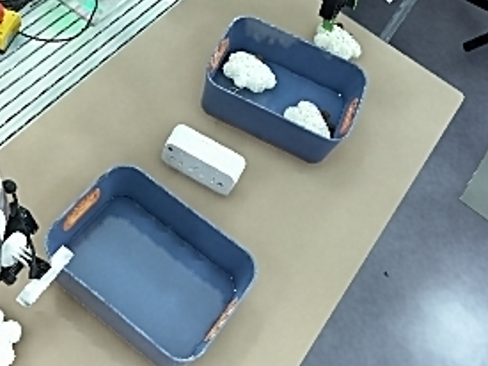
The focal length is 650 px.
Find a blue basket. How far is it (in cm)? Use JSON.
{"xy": [160, 295], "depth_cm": 99.7}
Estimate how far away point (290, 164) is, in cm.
120.1
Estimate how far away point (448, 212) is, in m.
2.32
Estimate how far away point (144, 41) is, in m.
1.29
